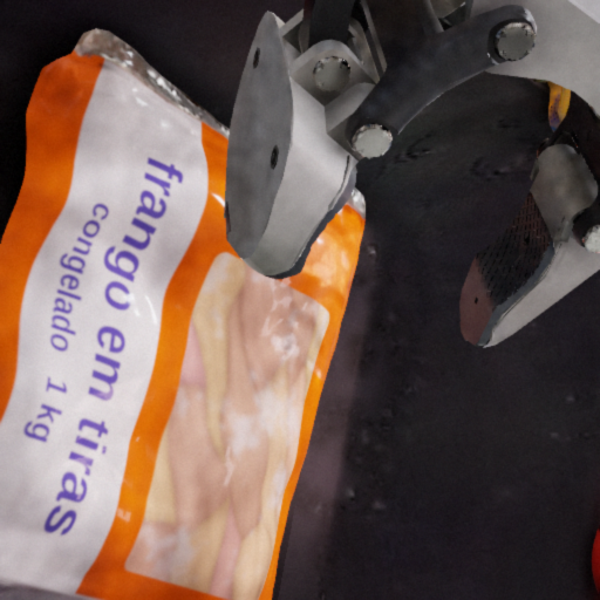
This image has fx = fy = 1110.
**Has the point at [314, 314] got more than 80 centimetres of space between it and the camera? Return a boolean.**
False

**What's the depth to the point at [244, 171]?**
24.8 centimetres.

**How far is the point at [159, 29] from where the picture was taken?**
About 44.7 centimetres.

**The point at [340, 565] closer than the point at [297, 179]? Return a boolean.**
False

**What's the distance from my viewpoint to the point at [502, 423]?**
Its depth is about 54.5 centimetres.

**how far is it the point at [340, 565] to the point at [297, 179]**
approx 35.7 centimetres

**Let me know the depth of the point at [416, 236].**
I'd estimate 57.5 centimetres.

